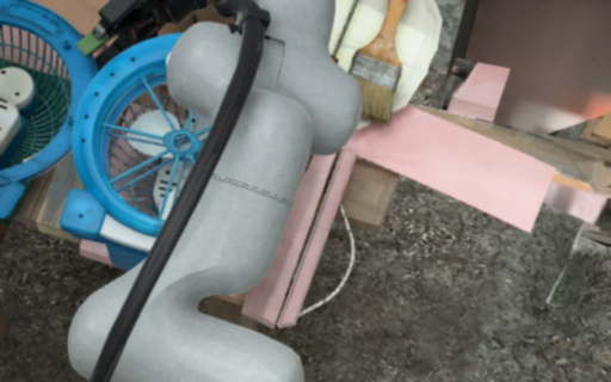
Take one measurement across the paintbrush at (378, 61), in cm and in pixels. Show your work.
Actual size ~ 6.6 cm
Endpoints: (352, 59), (400, 63)
Apparent size = sqrt((400 - 352)**2 + (63 - 59)**2) = 48 px
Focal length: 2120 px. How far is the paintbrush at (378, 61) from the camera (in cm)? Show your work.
Distance from the camera = focal length * actual size / apparent size = 2120 * 6.6 / 48 = 291.5 cm
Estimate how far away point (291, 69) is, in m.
2.325
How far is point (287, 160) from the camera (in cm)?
223.8
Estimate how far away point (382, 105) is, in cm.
281.9
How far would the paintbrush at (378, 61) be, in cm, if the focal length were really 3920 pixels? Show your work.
Distance from the camera = focal length * actual size / apparent size = 3920 * 6.6 / 48 = 539.0 cm
